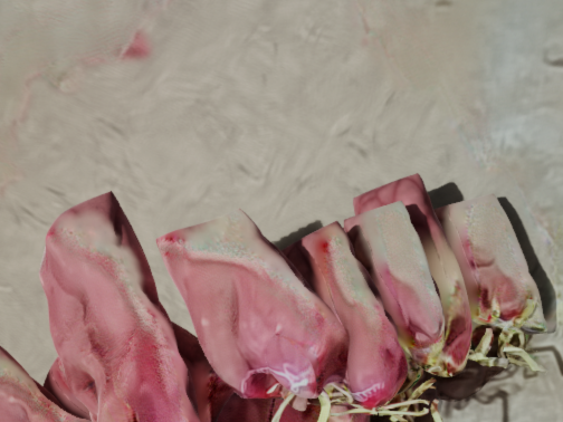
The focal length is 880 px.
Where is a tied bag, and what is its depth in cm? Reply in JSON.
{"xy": [93, 246], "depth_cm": 109.8}
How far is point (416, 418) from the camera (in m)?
1.424
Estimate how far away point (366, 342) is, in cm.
117.4
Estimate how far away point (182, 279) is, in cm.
113.2
